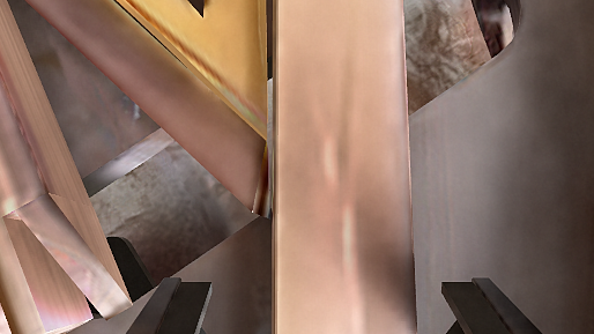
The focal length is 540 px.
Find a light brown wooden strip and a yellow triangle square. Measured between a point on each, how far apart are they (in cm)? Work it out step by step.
Light brown wooden strip: pixel (318, 9), depth ≈ 15.1 cm
Yellow triangle square: pixel (227, 142), depth ≈ 15.2 cm
Gap in the image plane ≈ 4.5 cm
Depth gap = 15.2 - 15.1 = 0.1 cm
Straight-line distance = √(gap in the image plane² + depth gap²) = √(4.5² + 0.1²) = 4.5 cm
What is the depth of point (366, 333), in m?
0.136
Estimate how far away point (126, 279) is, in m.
0.912
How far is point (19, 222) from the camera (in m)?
0.143
